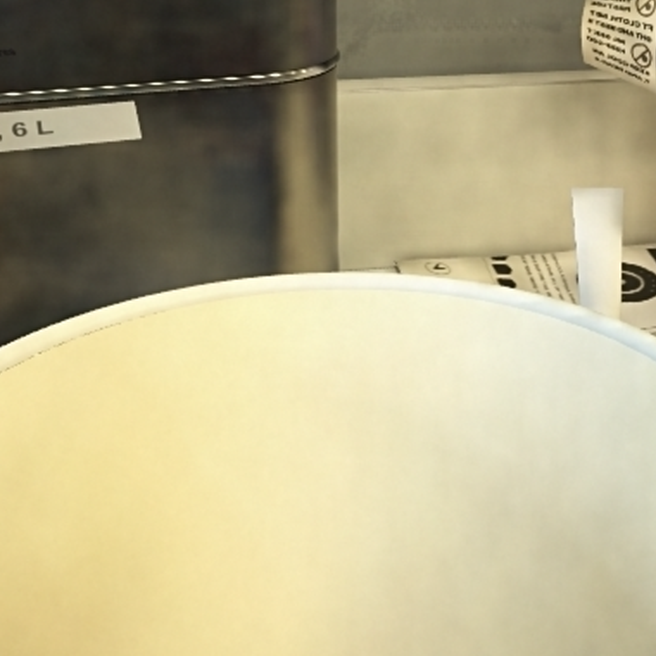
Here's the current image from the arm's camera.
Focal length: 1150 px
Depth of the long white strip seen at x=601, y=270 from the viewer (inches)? About 11.3 inches.
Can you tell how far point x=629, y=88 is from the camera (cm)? About 61.7 centimetres.
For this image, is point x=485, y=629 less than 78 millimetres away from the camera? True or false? False.
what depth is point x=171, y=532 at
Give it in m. About 0.151 metres.
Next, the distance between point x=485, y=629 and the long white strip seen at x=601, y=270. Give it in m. About 0.152 metres.
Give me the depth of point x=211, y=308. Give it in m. About 0.145 metres.
